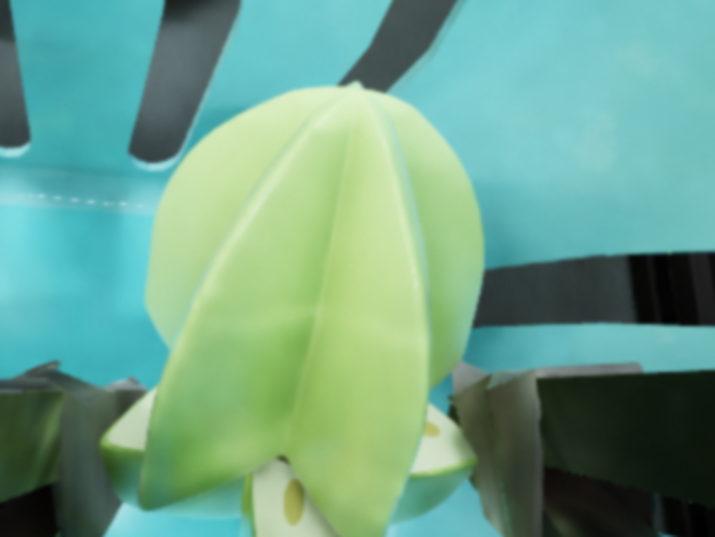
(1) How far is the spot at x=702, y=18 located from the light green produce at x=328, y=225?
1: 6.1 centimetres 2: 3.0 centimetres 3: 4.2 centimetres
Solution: 1
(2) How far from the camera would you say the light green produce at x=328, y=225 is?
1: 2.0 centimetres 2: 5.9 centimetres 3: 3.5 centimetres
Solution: 2
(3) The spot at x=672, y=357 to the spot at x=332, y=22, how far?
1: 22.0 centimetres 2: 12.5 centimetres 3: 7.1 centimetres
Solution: 3
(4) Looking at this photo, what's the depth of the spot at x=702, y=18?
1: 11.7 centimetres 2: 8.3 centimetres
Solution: 2
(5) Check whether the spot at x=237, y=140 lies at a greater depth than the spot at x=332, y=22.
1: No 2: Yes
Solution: 1
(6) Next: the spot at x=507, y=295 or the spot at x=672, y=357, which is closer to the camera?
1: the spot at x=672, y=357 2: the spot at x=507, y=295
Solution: 1
